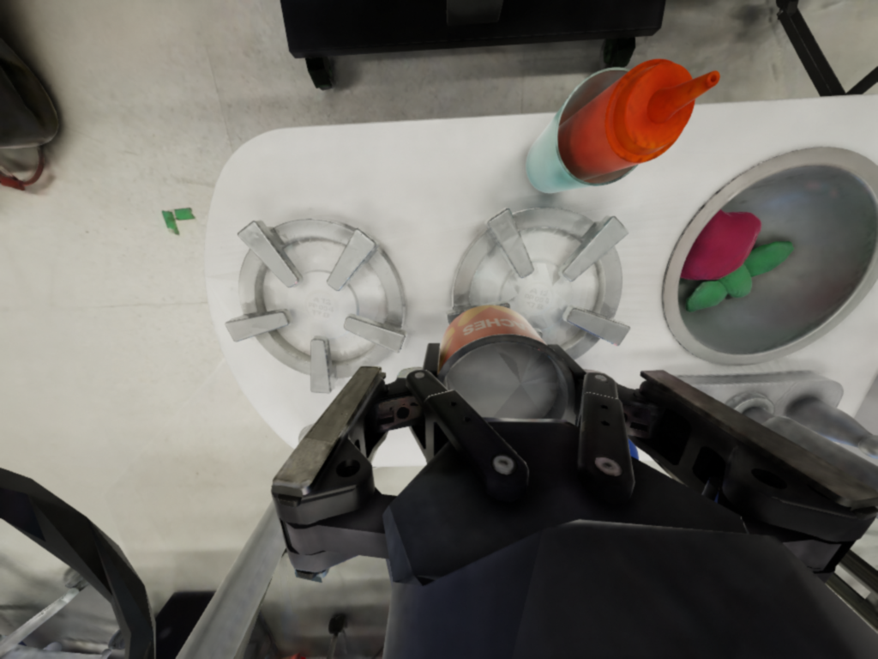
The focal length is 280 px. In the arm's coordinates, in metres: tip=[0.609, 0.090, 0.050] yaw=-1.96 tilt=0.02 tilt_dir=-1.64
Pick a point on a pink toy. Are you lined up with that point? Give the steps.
Pink toy: pixel (722, 244)
Spot straight below the gripper: (487, 347)
Offset right in the picture ≈ 0.193 m
Offset up in the picture ≈ 0.061 m
Picture right, in the arm's axes = (cos(yaw), sin(yaw)) = (cos(-1.96), sin(-1.96)) = (-0.379, -0.925)
Picture up, in the arm's axes = (-sin(yaw), cos(yaw)) = (0.925, -0.379)
Move = offset right × picture right + offset up × picture up = 0.193 × (-0.379, -0.925) + 0.061 × (0.925, -0.379) = (-0.017, -0.202) m
Target = tip + move = (0.609, 0.090) + (-0.017, -0.202) = (0.592, -0.112) m
Length of the move = √((-0.017)² + (-0.202)²) = 0.203 m
Lined up (within 0.02 m)? 0.203 ≥ 0.02, so no
